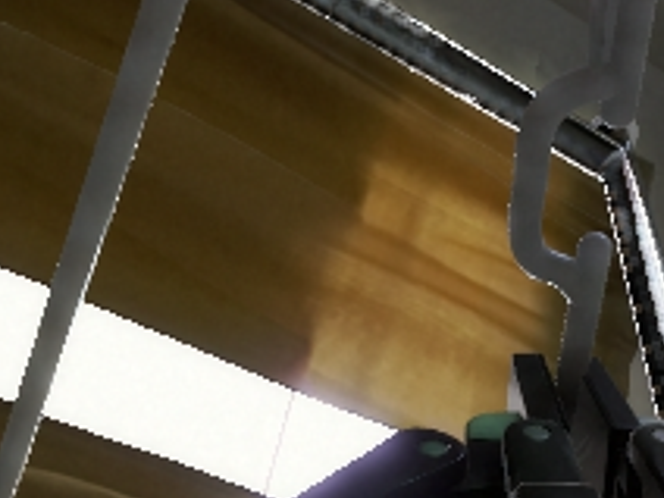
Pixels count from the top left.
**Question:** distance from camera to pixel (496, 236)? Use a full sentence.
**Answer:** In camera coordinates, pixel (496, 236) has a depth of 151 centimeters.

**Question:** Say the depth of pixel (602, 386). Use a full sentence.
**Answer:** Measured from the camera, pixel (602, 386) is 14 centimeters away.

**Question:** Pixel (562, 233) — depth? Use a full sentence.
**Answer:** The distance between the lens and pixel (562, 233) is 155 centimeters.

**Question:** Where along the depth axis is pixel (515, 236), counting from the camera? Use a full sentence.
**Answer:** Along the camera's viewing axis, pixel (515, 236) is 13 centimeters out.

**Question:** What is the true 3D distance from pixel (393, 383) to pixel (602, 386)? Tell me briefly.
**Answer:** Straight-line distance, pixel (393, 383) to pixel (602, 386): 119 centimeters.

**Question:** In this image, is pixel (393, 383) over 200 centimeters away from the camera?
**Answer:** no

